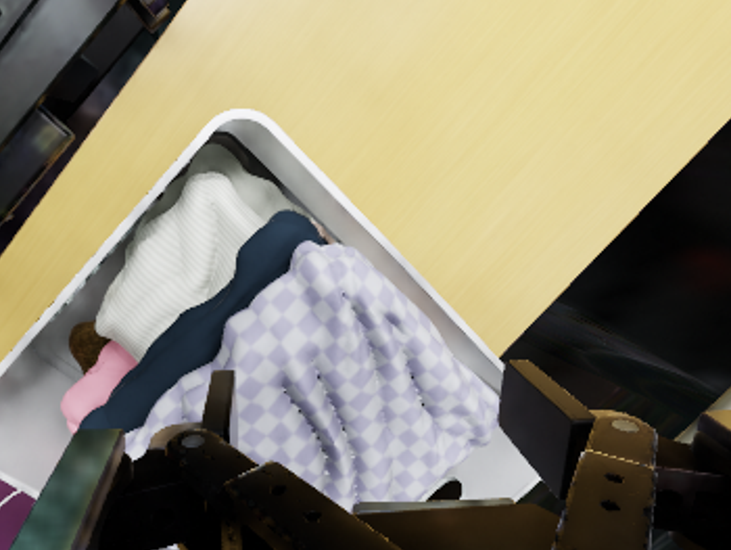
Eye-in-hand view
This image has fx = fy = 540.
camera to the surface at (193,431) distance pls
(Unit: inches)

The camera is 4.4 inches from the surface at (193,431).

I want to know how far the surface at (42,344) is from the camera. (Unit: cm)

The depth is 44.5 centimetres.

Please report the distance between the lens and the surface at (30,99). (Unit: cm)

39.1 centimetres from the camera.

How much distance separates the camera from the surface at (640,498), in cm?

Somewhere near 9.3 centimetres.

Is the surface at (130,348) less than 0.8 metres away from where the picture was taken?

yes

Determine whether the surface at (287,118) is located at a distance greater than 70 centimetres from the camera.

no

